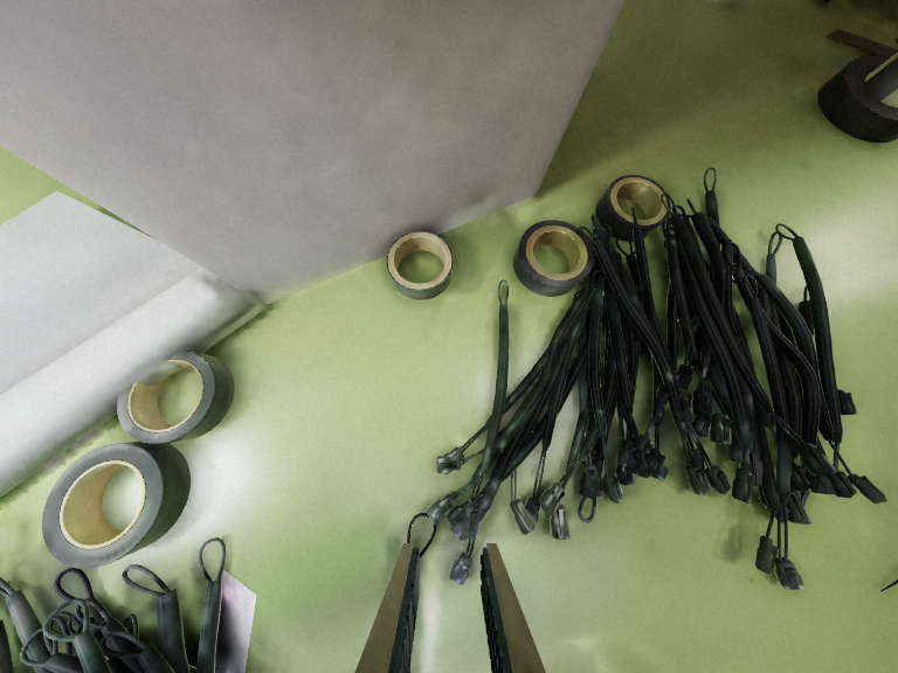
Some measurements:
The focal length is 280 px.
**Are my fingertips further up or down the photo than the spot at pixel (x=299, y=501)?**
The fingertips are further down in the photo.

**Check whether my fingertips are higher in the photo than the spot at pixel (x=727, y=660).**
Yes.

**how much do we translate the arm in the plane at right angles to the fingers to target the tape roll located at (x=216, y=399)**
Move the gripper 14.0 centimeters to the left and 6.5 centimeters up.

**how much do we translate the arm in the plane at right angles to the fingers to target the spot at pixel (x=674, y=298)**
Move the gripper 15.6 centimeters to the right and 13.1 centimeters up.

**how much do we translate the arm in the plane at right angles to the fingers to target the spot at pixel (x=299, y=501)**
Move the gripper 9.0 centimeters to the left and 0.4 centimeters up.

